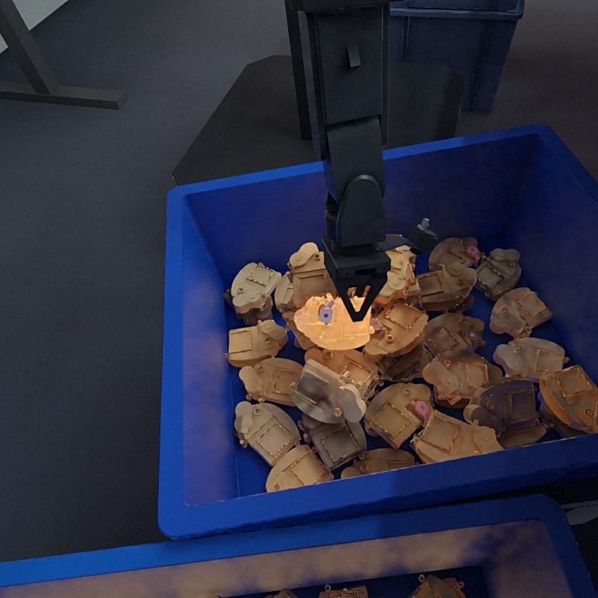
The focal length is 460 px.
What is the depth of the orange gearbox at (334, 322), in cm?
63.6
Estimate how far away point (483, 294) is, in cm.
83.4
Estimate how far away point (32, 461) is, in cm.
95.1
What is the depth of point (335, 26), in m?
0.41
